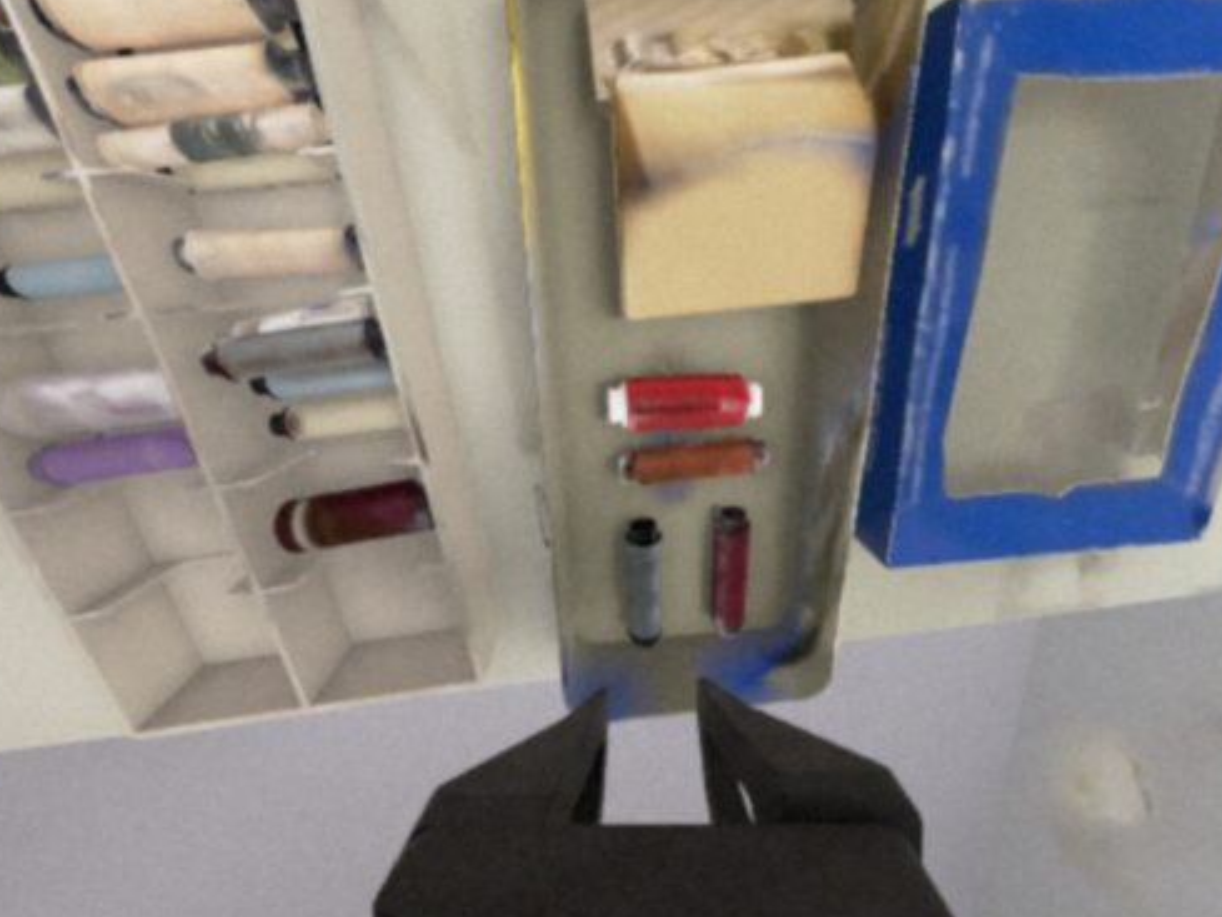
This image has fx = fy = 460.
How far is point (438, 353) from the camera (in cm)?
17.6
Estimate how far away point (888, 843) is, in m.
0.062
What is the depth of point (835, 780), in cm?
6.8
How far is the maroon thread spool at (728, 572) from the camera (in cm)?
21.3
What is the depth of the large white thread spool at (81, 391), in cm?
14.8
